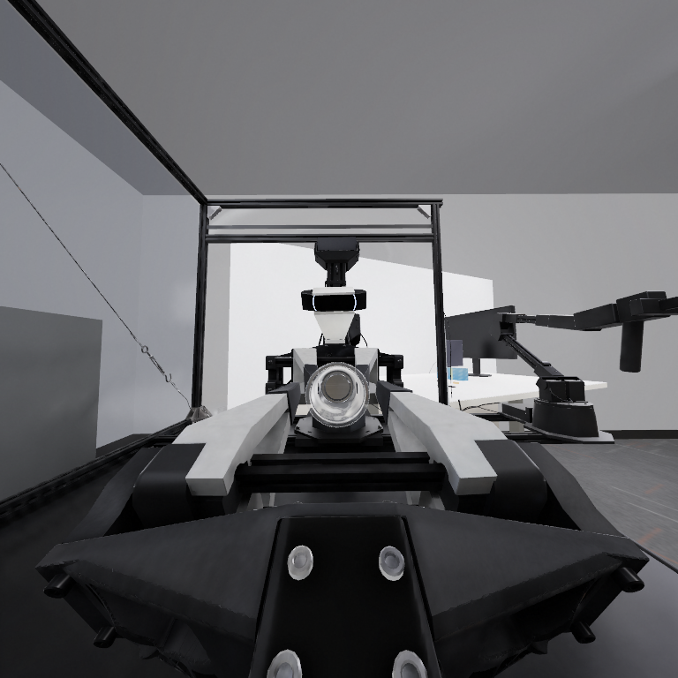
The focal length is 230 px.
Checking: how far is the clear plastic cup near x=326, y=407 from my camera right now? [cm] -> 18
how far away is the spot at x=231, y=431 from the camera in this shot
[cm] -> 8
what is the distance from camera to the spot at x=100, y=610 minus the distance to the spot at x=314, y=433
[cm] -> -44
